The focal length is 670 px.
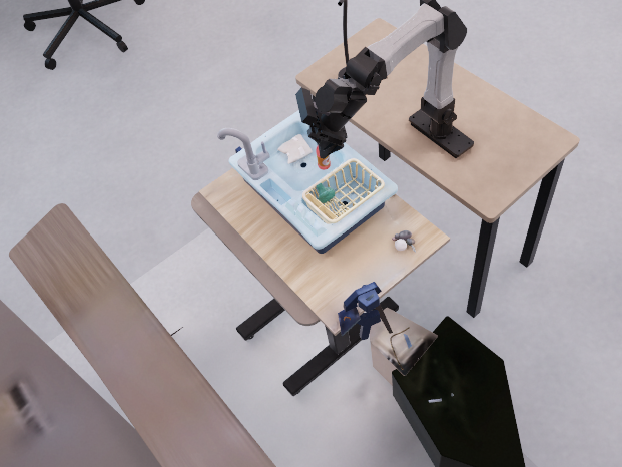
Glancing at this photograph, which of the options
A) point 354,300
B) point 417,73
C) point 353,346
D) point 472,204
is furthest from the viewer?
point 353,346

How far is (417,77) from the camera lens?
6.761 ft

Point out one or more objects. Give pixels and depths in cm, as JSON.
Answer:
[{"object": "gray faucet spout", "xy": [245, 141], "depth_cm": 166.1}, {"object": "yellow dish rack", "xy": [328, 217], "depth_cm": 166.2}, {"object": "blue clamp", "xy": [362, 296], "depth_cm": 155.6}]

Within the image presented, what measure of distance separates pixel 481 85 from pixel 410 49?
573 mm

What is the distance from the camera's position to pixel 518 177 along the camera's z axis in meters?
1.81

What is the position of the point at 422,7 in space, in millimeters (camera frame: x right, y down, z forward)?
(254, -516, 1522)

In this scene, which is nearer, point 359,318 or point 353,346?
point 359,318

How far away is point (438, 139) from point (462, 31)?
1.246ft

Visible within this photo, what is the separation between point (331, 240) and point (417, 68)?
74.7 centimetres

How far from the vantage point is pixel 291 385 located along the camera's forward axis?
7.219 ft

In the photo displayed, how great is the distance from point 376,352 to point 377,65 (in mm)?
989

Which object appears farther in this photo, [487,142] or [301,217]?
[487,142]

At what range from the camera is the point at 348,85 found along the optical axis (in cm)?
147.4

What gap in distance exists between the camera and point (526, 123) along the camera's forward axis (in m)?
1.91

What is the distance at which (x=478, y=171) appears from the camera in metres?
1.84

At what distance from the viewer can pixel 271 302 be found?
2380 mm

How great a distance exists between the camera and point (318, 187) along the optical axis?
1.71 m

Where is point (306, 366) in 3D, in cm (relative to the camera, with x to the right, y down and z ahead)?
(-1.3, 44.4, 223.1)
